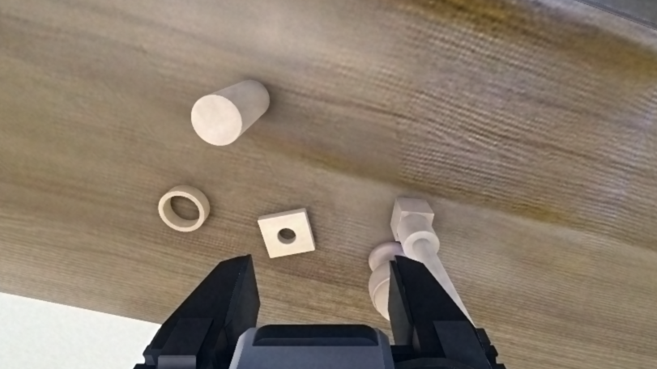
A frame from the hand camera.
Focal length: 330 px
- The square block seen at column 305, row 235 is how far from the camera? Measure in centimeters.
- 31.3cm.
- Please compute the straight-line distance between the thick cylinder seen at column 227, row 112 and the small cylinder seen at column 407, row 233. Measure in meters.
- 0.159m.
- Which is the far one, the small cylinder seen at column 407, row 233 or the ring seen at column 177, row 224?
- The ring.
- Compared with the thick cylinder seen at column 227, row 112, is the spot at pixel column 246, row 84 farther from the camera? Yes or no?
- Yes.
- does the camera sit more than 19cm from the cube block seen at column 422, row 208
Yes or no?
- Yes.
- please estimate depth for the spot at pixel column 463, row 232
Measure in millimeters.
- 321mm.
